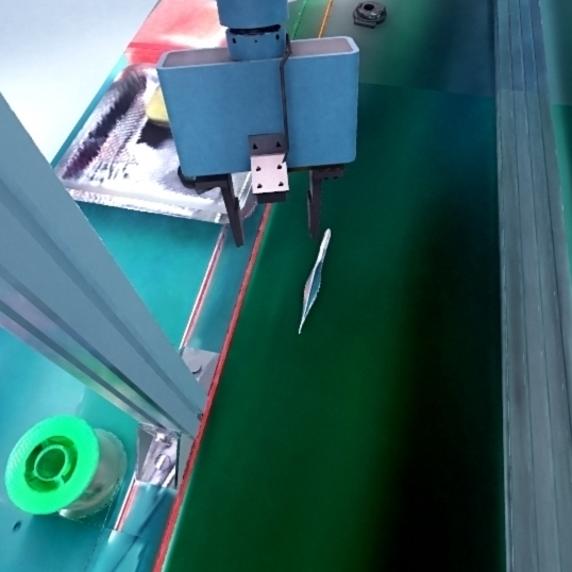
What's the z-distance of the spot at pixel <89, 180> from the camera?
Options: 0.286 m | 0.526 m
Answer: 0.526 m
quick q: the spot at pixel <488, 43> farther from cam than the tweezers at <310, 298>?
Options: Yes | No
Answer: Yes
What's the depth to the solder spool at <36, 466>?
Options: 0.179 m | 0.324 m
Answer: 0.324 m
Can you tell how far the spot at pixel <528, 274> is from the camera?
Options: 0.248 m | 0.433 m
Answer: 0.433 m
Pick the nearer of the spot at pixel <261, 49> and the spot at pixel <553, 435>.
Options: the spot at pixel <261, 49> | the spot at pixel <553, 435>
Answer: the spot at pixel <261, 49>
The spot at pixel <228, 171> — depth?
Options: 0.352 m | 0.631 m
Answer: 0.352 m
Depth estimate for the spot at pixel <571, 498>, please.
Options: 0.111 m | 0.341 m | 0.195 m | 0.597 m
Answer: 0.341 m
